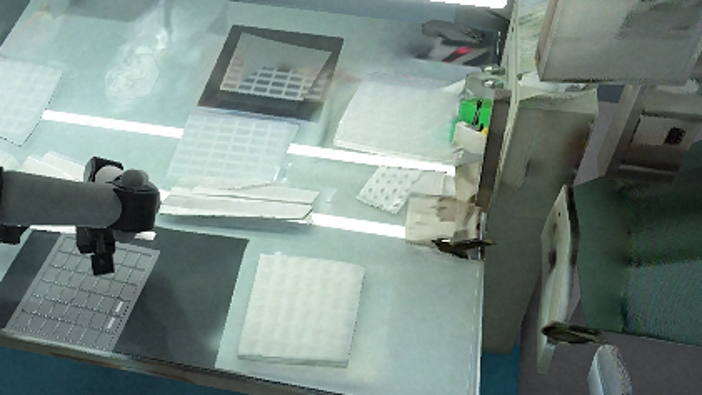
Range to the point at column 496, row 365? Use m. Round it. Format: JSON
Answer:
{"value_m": 2.4}
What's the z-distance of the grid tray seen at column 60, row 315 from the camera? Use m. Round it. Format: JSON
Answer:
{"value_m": 1.6}
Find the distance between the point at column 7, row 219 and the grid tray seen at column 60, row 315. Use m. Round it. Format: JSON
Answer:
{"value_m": 0.6}
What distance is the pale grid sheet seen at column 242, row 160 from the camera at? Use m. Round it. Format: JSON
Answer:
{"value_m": 1.9}
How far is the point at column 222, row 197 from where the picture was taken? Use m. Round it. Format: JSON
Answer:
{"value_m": 1.8}
